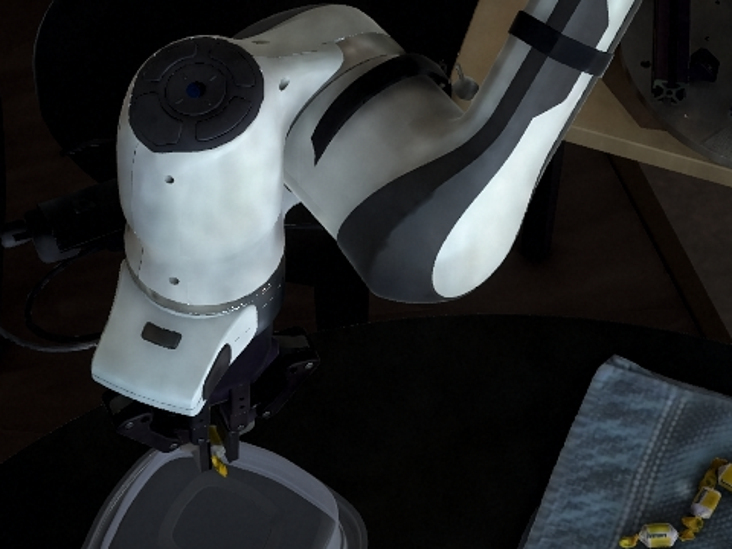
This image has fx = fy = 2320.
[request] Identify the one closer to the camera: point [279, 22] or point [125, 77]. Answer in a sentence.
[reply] Point [279, 22] sits closer.
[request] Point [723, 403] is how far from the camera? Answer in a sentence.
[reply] That's 5.3 ft.
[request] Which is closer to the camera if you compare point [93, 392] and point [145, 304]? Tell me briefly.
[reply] Going with point [145, 304].
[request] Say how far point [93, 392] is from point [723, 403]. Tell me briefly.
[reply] Looks like 3.4 ft.
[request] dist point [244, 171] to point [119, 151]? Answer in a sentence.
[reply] They're about 0.2 ft apart.
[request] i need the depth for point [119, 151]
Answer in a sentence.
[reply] I'd say 3.9 ft.
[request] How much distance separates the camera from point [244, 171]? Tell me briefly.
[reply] 3.9 ft or so.
